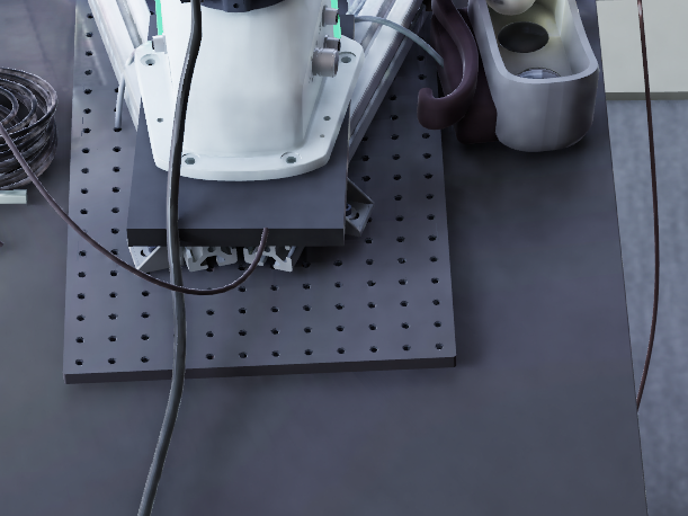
Input: what is distance of the spot at pixel (622,238) to the camera
(in meters) Just the number.
Output: 4.39
Input: What is the depth value of the spot at pixel (602,318) (meters)? Just the number.
Output: 3.21
Input: Kindly provide the distance between the spot at pixel (2,423) and the spot at pixel (55,441). (in meters) Just the number.
Output: 0.05
Input: From the camera, how far is the spot at pixel (104,222) (meters)? Just the number.
Output: 3.30
Input: How much distance separates the camera from the spot at pixel (2,423) (meters)? Just the number.
Output: 3.15
Input: How far is it from the spot at pixel (622,238) over to the spot at pixel (410,358) (meters)? Just the number.
Output: 1.25
